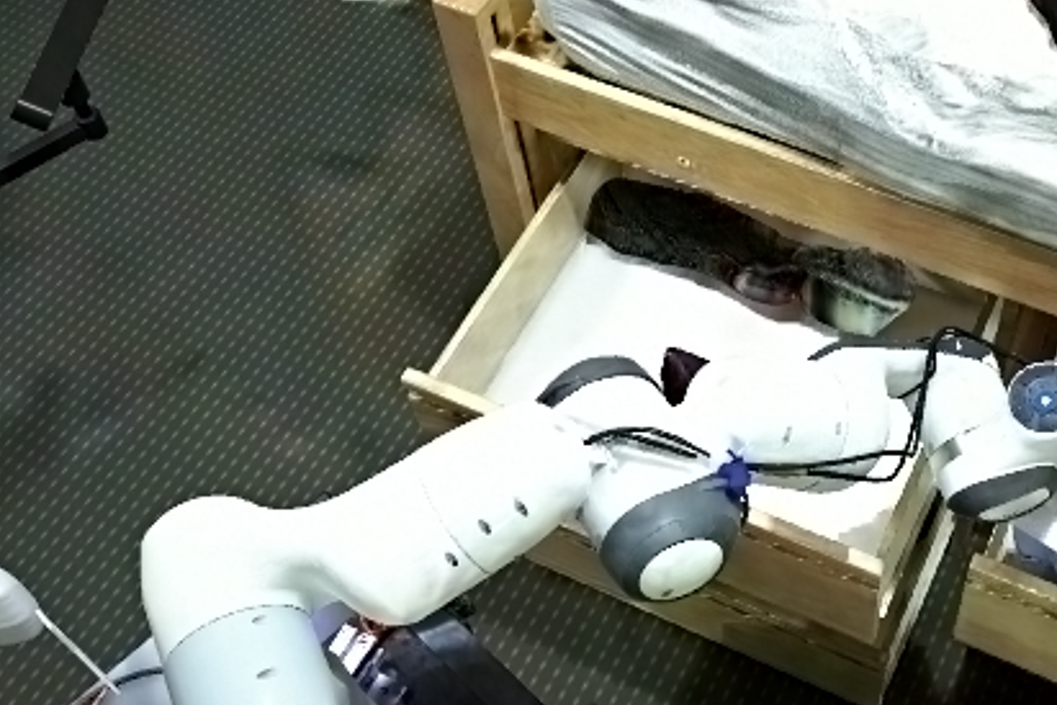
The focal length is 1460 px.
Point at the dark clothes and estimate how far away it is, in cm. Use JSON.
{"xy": [628, 225], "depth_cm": 197.8}
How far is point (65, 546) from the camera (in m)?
2.42
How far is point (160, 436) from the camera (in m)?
2.54
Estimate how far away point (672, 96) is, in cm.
166.6
